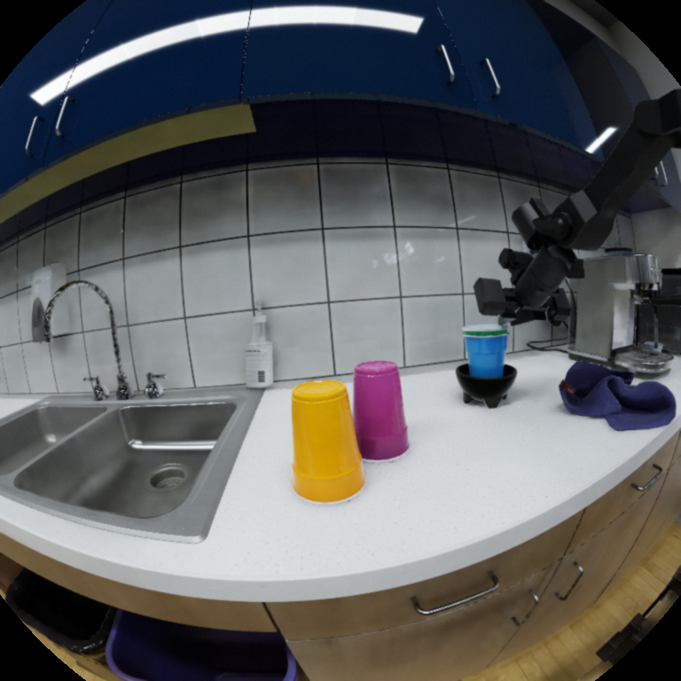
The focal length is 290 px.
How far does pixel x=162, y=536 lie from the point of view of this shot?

About 20.6 centimetres.

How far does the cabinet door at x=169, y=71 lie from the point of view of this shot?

About 31.3 centimetres.

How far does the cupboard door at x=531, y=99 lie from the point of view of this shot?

About 39.9 centimetres.

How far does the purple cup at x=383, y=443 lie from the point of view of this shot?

About 35.2 centimetres.

